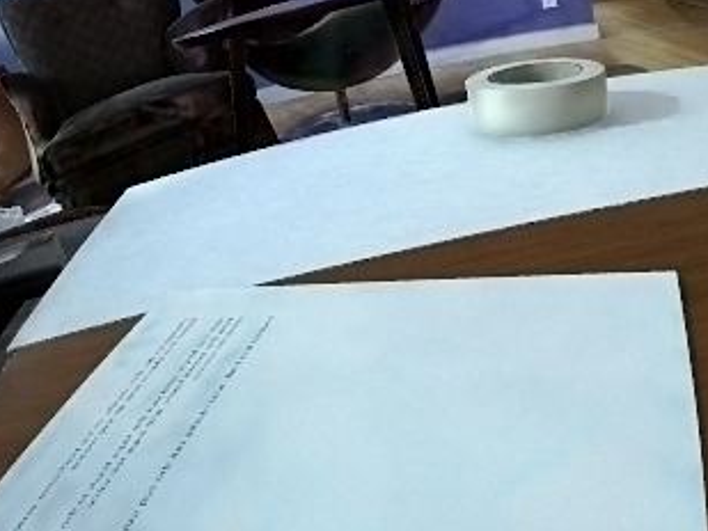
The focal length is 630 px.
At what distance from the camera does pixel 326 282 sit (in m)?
0.332

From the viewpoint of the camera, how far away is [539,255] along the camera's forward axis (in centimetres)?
30.3

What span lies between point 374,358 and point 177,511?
0.101 metres

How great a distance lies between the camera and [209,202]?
0.505 meters

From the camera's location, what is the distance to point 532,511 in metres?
0.170

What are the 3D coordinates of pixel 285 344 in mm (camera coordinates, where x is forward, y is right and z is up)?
(285, -31, -36)

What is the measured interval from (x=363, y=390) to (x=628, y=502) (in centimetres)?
11.2

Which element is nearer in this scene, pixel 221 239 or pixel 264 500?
pixel 264 500

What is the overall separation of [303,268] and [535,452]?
0.192 metres

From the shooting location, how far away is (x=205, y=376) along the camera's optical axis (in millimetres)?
278

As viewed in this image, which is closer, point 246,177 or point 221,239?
point 221,239

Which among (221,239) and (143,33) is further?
(143,33)

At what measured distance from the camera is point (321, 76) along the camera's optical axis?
1758mm

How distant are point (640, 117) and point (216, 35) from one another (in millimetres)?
742

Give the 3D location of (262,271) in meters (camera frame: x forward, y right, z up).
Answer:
(0.364, -0.053, -0.003)

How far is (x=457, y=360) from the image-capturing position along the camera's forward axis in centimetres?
24.4

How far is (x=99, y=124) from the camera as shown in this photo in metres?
1.377
